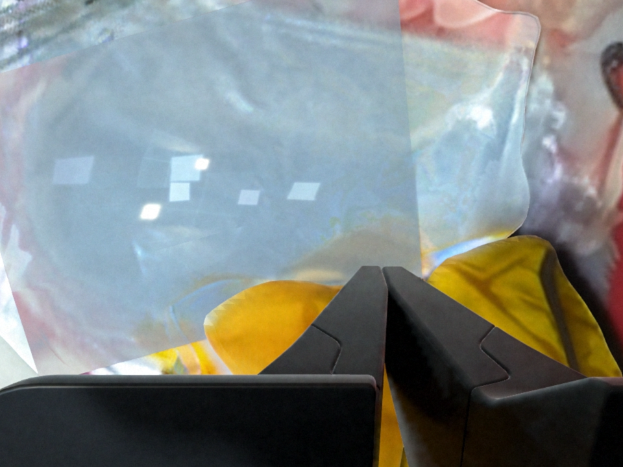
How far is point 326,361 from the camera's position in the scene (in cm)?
6.4

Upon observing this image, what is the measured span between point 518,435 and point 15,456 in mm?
40

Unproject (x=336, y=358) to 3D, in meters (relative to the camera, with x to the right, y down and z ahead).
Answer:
(0.003, 0.015, 0.065)

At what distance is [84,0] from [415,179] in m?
0.200

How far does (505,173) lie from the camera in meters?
0.264

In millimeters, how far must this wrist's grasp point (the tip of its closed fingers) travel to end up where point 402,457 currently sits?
171

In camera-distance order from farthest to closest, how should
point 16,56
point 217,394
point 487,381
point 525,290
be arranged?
point 16,56 → point 525,290 → point 487,381 → point 217,394

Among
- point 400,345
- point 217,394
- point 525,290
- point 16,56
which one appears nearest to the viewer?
point 217,394

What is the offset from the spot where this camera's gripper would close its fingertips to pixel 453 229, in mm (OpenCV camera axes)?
(60, -14, 162)

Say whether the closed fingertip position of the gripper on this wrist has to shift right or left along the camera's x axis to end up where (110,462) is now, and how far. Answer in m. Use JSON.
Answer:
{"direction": "left", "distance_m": 0.028}

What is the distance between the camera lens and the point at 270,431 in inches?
1.42

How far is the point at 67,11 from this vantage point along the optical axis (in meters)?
0.287

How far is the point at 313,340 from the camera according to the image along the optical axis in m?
0.070

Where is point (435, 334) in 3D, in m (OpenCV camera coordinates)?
(0.017, 0.014, 0.072)

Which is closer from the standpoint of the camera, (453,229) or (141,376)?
(141,376)

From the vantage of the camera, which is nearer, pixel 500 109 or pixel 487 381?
pixel 487 381

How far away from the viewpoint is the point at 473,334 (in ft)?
0.235

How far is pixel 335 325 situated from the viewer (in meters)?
0.075

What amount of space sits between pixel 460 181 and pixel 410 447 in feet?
0.664

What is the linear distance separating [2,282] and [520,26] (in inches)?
12.63

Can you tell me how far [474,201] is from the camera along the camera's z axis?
0.879 ft

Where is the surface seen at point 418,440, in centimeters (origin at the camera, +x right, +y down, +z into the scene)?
(1.6, 3.1, 8.0)

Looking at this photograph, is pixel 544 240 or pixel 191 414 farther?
pixel 544 240

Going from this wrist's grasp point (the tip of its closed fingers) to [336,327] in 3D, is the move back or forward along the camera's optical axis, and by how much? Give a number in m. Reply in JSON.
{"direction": "back", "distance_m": 0.036}

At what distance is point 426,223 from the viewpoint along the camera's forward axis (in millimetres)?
274

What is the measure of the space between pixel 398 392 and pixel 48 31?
0.946 ft
